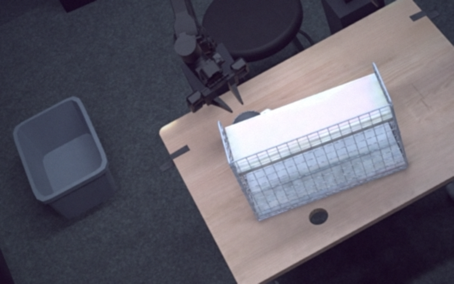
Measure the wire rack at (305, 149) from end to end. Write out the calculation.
True span ≈ 40.1 cm
Edge pixels: (234, 173), (394, 113)
Span in the image = sqrt((394 - 234)^2 + (173 - 113)^2) = 171 px
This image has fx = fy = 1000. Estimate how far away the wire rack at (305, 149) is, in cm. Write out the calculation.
Distance = focal length * true span / span in the image = 1000 * 40.1 / 171 = 234.5 cm
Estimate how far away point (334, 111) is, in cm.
238.1
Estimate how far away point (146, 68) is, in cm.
389.1
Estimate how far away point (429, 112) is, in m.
2.554
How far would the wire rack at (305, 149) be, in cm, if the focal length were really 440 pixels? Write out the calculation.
Distance = focal length * true span / span in the image = 440 * 40.1 / 171 = 103.2 cm
